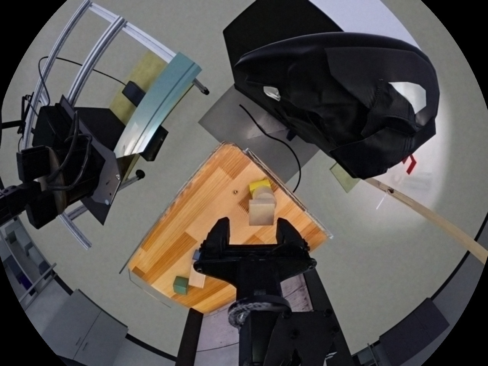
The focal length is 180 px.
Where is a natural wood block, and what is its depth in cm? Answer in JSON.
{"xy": [265, 211], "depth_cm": 20.0}
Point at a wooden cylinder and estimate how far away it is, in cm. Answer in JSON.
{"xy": [267, 193], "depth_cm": 21.0}
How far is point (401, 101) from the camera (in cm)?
21.6
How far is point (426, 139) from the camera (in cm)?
23.8
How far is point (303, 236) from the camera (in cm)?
29.9
